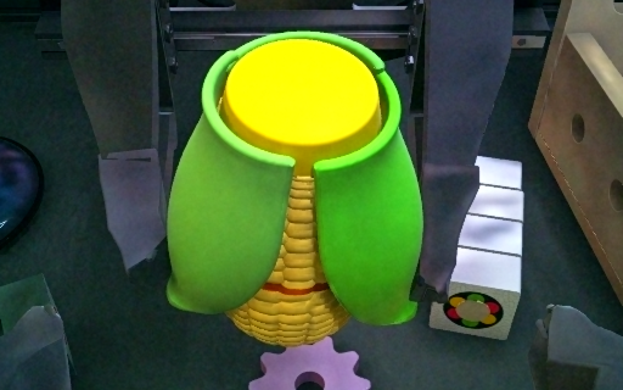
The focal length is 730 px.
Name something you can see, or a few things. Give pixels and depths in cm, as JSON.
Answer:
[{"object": "white sushi slice", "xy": [489, 237], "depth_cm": 35.0}]

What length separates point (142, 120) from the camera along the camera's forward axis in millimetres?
160

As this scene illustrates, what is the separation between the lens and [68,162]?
1.464 ft

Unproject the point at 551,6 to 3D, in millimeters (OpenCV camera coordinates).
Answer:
(187, -146, 567)

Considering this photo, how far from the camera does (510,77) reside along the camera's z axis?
1.671 feet

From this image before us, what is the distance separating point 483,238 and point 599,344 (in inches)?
10.43

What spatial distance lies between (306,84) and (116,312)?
0.892 feet

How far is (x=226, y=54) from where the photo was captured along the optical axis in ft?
0.416

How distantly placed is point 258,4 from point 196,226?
11.9cm

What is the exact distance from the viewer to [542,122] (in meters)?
0.446

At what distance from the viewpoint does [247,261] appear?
0.422 feet

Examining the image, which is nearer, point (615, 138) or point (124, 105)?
point (124, 105)

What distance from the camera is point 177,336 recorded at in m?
0.354

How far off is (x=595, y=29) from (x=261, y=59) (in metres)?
0.330

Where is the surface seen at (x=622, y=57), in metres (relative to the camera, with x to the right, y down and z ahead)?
(0.179, -0.079, 0.419)

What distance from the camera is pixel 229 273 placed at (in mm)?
132

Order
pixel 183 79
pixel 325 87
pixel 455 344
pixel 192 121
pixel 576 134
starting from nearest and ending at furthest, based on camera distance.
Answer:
1. pixel 325 87
2. pixel 455 344
3. pixel 576 134
4. pixel 192 121
5. pixel 183 79

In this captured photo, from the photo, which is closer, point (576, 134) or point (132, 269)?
point (132, 269)
